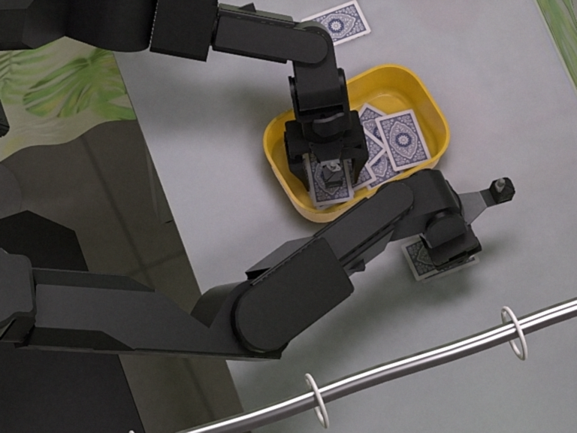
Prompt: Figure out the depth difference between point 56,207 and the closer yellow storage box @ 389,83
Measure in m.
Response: approximately 0.8 m

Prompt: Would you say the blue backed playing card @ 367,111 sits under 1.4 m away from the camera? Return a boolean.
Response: false

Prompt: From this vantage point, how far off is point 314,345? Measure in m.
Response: approximately 3.0 m

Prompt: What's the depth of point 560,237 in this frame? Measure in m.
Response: approximately 3.0 m

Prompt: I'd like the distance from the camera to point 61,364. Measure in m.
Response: approximately 3.5 m

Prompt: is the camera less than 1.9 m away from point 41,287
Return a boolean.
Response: false

